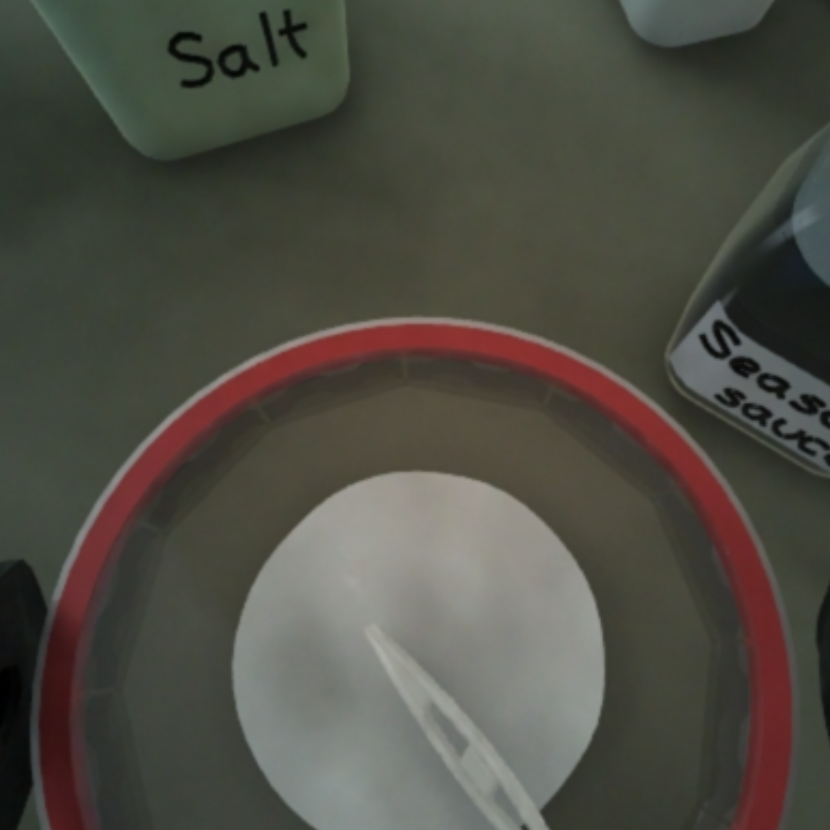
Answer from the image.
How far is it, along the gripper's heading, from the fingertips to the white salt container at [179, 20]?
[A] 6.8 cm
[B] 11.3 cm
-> B
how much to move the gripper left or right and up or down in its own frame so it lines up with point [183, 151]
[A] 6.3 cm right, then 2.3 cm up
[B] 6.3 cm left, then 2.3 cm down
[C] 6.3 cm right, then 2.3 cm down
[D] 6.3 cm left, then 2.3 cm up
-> D
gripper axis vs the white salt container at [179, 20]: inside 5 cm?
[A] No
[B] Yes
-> A
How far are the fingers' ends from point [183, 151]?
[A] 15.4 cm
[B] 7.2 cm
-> A
